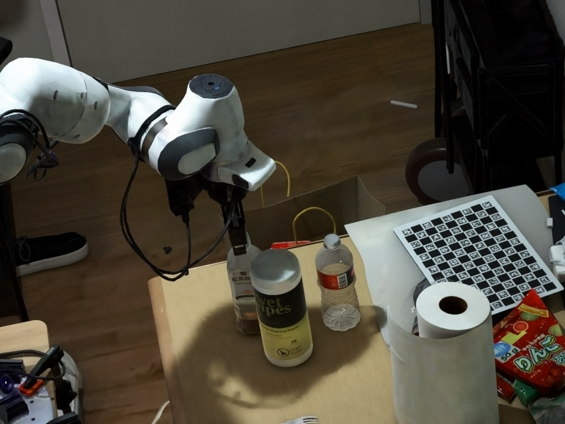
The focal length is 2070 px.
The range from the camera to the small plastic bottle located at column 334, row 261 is 3.52 m.
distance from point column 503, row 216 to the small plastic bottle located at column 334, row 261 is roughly 0.41 m
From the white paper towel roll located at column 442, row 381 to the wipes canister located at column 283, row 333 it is 0.35 m.
